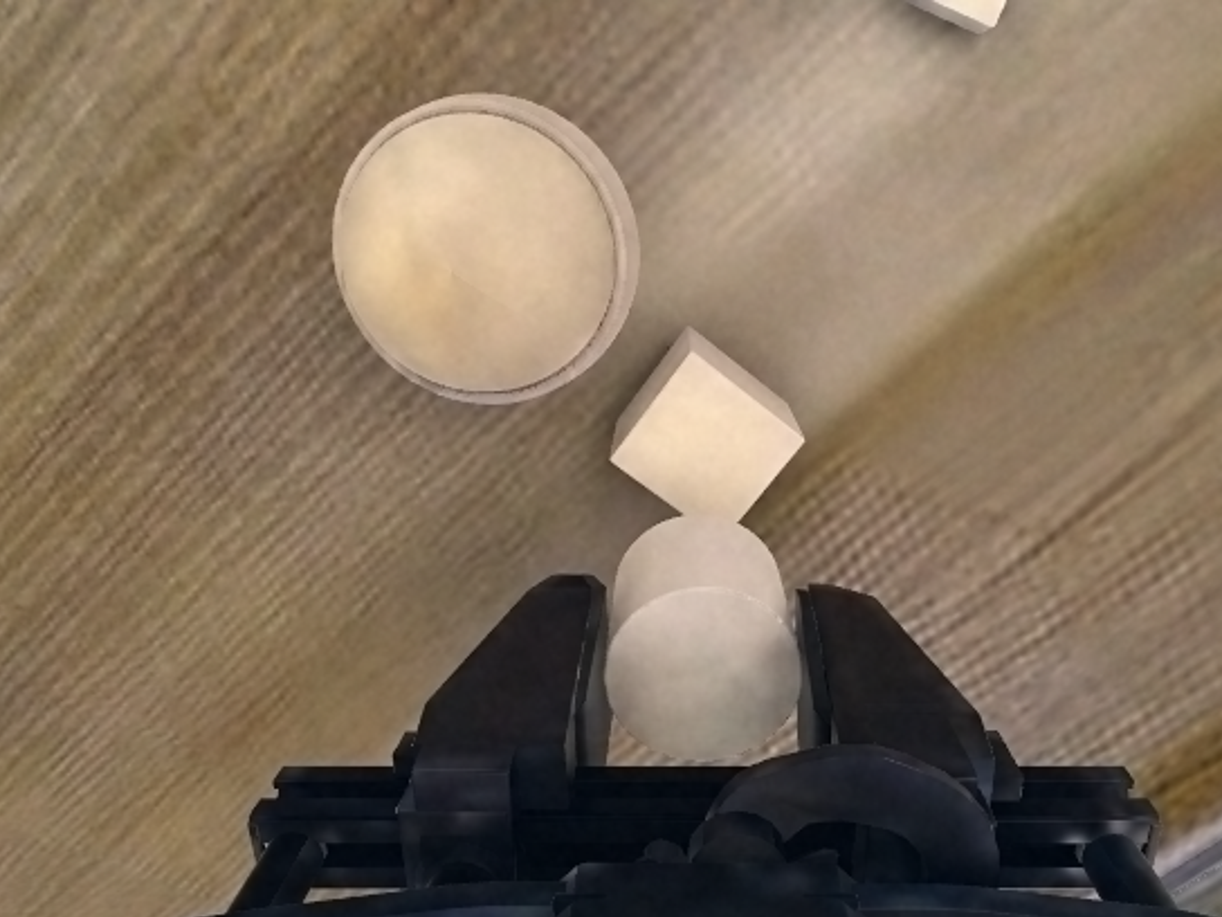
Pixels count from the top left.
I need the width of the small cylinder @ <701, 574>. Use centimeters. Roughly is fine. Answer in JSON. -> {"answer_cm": 3}
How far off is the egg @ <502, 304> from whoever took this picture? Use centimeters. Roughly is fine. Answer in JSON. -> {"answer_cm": 13}
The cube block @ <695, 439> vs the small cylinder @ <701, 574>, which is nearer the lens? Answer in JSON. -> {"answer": "small cylinder"}
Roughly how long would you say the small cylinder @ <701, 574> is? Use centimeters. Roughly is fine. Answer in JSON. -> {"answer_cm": 4}
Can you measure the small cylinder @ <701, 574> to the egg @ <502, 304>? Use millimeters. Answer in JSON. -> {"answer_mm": 48}
